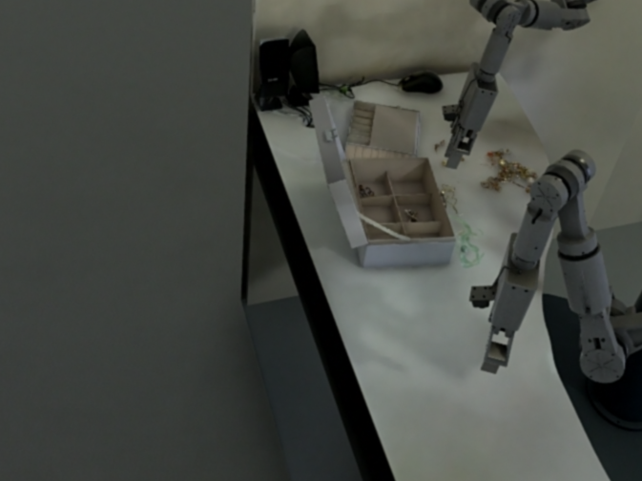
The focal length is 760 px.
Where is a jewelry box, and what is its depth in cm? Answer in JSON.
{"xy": [391, 182], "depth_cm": 155.4}
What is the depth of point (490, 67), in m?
1.397
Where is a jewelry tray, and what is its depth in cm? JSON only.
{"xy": [363, 151], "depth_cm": 159.6}
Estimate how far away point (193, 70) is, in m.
3.004
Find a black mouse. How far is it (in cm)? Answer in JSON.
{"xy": [431, 85], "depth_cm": 182.3}
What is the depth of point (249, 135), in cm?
180.6
